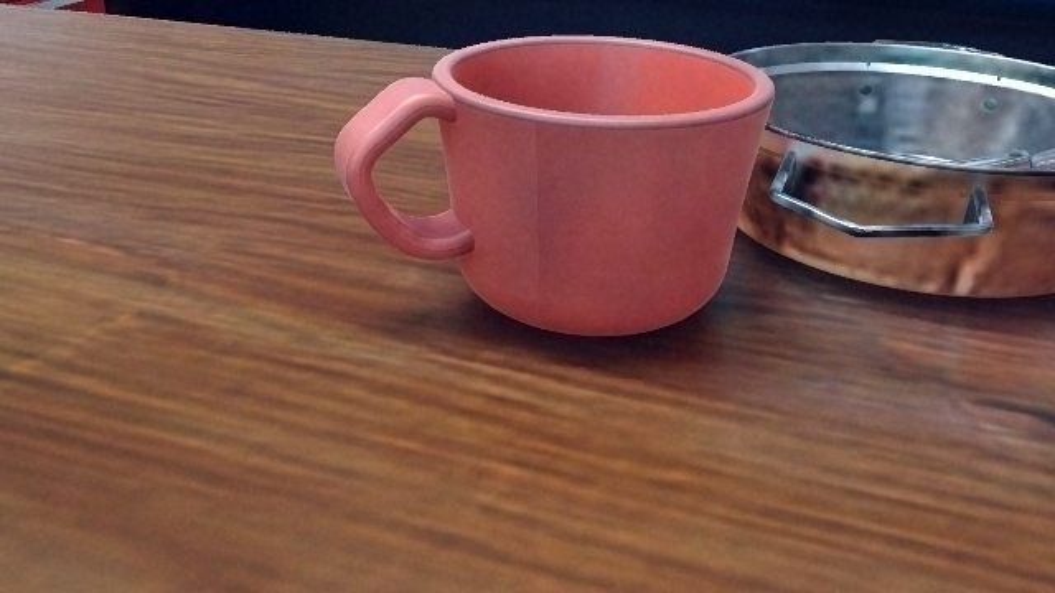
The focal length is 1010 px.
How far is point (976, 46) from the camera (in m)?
0.486
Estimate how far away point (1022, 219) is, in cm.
18.1
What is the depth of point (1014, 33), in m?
0.479
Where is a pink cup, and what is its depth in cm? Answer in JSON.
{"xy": [599, 211], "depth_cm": 15.9}
